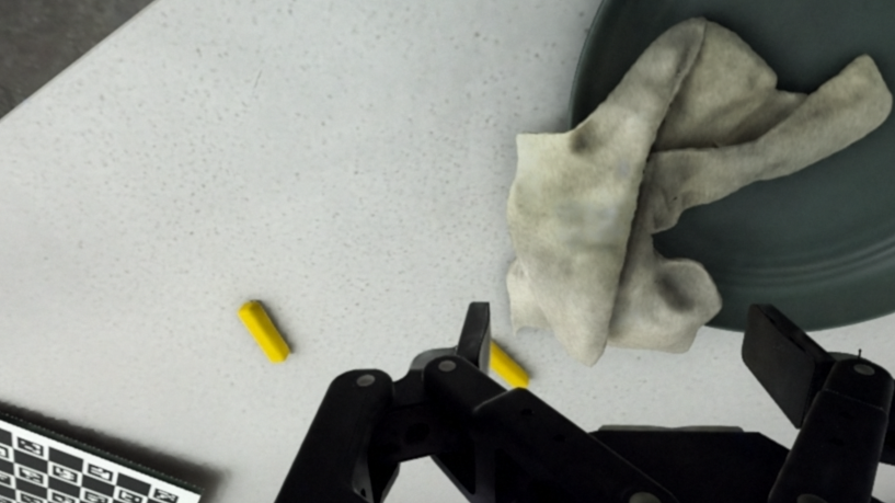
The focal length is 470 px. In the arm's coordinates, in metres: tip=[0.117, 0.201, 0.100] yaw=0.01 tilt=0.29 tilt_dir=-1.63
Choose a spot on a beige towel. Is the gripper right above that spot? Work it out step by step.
Beige towel: at (578, 224)
Spot straight below the gripper: (598, 249)
Error right in the picture ≈ -0.009 m
Error up in the picture ≈ 0.008 m
Picture right, in the arm's axes = (cos(yaw), sin(yaw)) = (cos(0.01), sin(0.01)) = (1.000, 0.010)
Picture up, in the arm's axes = (-sin(yaw), cos(yaw)) = (-0.010, 1.000)
Move = error right × picture right + error up × picture up = -0.009 × (1.000, 0.010) + 0.008 × (-0.010, 1.000) = (-0.009, 0.008) m
Goal = tip + move = (0.117, 0.201) + (-0.009, 0.008) = (0.108, 0.209) m
Distance to move = √((-0.009)² + 0.008²) = 0.012 m
Lined up (within 0.02 m)? 0.012 < 0.02, so yes
